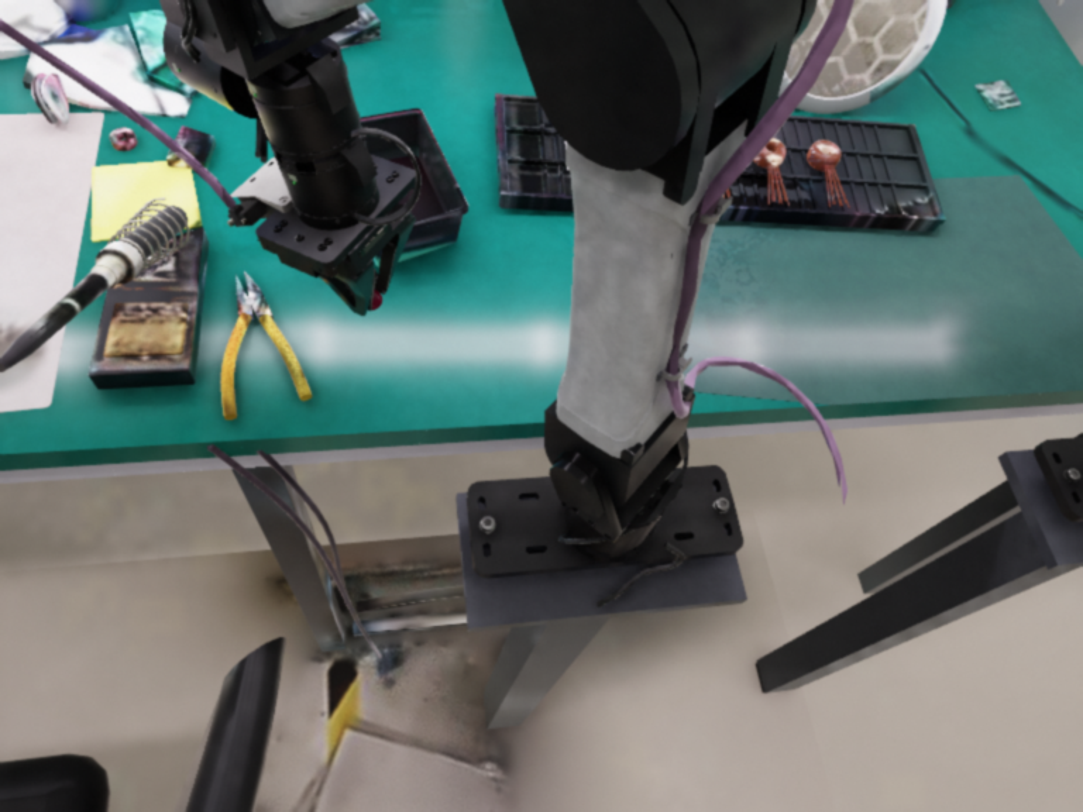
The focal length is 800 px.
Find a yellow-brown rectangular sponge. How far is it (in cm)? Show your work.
Location: (124, 330)
Edges: (108, 330), (185, 330)
Size in pixels = 185 - 108 = 77 px
True size ≈ 5.7 cm
Depth = focal length × true size / size in pixels = 800 × 5.7 / 77 = 59.2 cm
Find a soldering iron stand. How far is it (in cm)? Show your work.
Location: (161, 282)
Edges: (140, 387), (159, 199)
Size in pixels = √((159 - 140)² + (387 - 199)²) = 189 px
True size ≈ 15.3 cm
Depth = focal length × true size / size in pixels = 800 × 15.3 / 189 = 64.8 cm
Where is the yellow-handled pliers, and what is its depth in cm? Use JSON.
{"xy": [264, 317], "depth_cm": 66.7}
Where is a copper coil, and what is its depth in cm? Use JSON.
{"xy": [773, 154], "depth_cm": 80.7}
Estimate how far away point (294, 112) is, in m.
0.452
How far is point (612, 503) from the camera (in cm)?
48.2
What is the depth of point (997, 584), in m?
0.819
